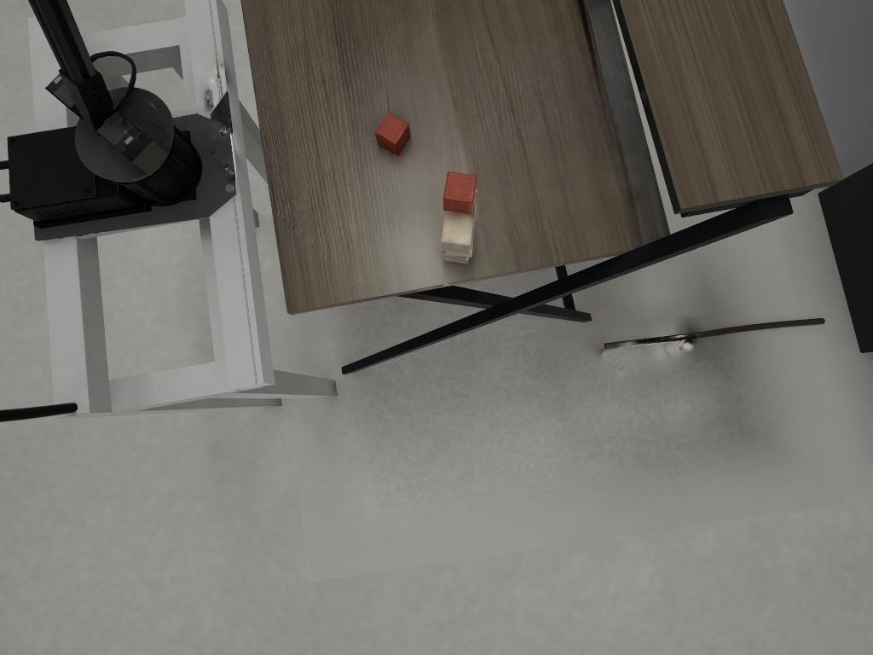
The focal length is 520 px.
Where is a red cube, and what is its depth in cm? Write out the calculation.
Location: (453, 197)
Endpoints: (456, 212), (462, 173)
Size in pixels = sqrt((462 - 456)**2 + (212 - 173)**2) = 39 px
Actual size ~ 3.9 cm
Distance from the camera = focal length * actual size / size in pixels = 520 * 3.9 / 39 = 52.0 cm
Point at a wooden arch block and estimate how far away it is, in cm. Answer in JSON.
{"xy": [456, 240], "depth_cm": 52.1}
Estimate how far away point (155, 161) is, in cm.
52.7
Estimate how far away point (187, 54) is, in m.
0.692
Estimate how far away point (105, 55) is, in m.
0.542
